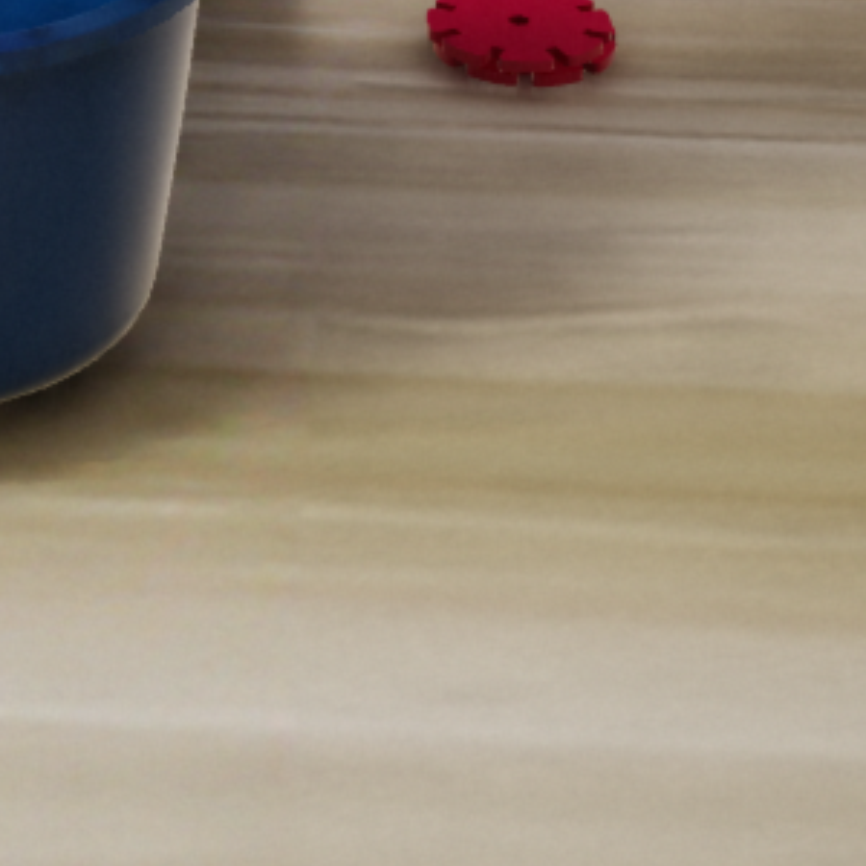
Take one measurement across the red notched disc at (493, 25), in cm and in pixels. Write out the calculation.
Real span ≈ 3.2 cm
Edge pixels: (427, 25), (611, 25)
Span in the image = 611 − 427 = 184 px
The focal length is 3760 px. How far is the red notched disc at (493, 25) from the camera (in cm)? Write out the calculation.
Distance from the camera = focal length × real span / span in the image = 3760 × 3.2 / 184 = 65.4 cm
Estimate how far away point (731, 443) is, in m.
0.552
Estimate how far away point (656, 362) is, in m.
0.571
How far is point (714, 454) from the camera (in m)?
0.549
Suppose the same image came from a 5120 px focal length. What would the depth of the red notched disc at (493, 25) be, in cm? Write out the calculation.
Distance from the camera = focal length × real span / span in the image = 5120 × 3.2 / 184 = 89.0 cm
